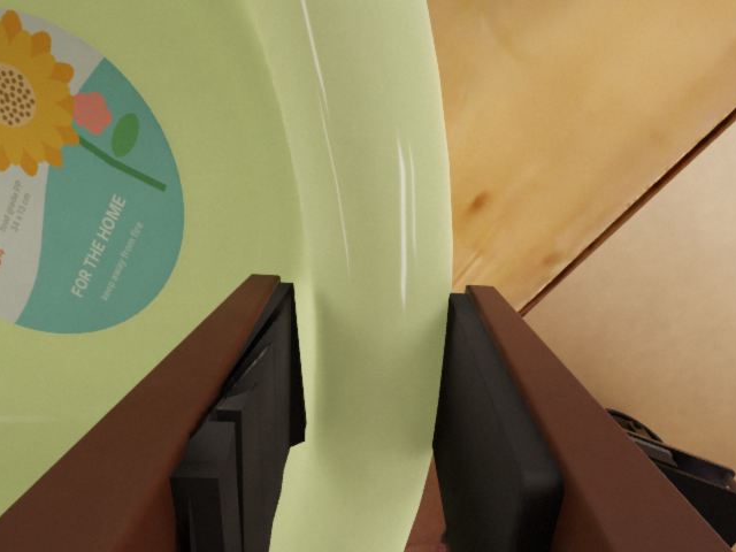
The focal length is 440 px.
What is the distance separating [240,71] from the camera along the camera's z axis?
165 mm

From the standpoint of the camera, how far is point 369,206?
5.1cm

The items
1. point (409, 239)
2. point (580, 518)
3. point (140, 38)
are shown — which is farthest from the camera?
point (140, 38)

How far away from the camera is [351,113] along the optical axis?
4.8 cm

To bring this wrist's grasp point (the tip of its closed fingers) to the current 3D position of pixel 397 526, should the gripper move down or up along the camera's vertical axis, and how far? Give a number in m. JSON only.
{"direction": "down", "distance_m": 0.026}

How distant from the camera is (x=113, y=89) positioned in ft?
0.588

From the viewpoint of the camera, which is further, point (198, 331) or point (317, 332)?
point (317, 332)

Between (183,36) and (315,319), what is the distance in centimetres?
15.4

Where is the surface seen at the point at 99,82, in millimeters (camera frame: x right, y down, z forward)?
(-107, -78, 179)

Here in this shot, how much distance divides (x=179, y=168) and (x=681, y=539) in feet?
0.655

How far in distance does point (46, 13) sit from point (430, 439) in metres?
0.212

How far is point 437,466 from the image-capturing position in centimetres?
6.3

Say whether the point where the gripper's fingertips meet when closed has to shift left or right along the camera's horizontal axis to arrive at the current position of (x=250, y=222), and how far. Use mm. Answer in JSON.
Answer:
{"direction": "left", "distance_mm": 51}

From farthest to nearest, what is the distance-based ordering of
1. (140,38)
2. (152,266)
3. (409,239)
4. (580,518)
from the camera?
(152,266) → (140,38) → (409,239) → (580,518)

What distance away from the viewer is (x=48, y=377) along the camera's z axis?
0.229 metres

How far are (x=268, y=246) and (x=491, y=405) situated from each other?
162mm

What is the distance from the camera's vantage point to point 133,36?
17.3 cm

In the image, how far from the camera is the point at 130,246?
0.201 m

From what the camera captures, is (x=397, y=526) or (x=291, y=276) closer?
(x=397, y=526)

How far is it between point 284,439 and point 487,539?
32mm

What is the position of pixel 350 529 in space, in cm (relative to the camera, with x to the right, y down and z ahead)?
(-0.3, 3.9, 6.8)

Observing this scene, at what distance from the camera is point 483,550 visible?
0.039m

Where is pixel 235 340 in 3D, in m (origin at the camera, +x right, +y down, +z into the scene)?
(-0.013, 0.007, 0.045)

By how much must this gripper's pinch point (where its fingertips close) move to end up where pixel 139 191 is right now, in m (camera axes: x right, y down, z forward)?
(-0.098, -0.050, 0.125)

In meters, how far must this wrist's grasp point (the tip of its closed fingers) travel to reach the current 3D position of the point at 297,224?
0.108

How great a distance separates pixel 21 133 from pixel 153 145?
57 millimetres

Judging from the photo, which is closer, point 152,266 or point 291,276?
point 291,276
